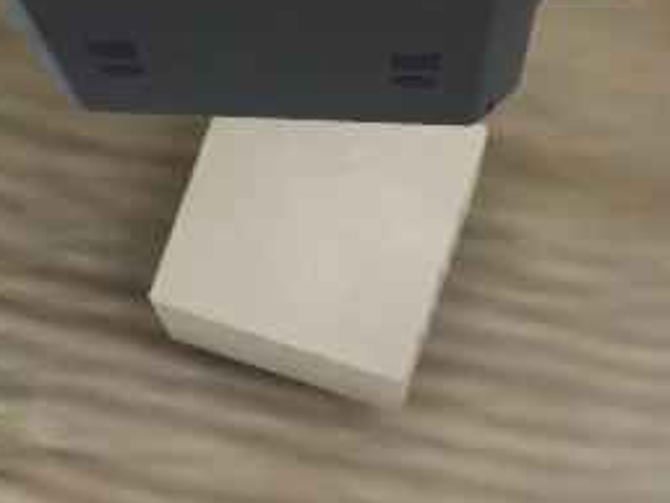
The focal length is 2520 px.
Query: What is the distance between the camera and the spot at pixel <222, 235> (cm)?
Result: Roughly 27.2 cm.
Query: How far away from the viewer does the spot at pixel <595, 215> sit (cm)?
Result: Roughly 30.2 cm.
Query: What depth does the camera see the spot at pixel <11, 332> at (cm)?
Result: Roughly 30.1 cm.
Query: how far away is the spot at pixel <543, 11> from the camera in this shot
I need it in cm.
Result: Roughly 30.7 cm.
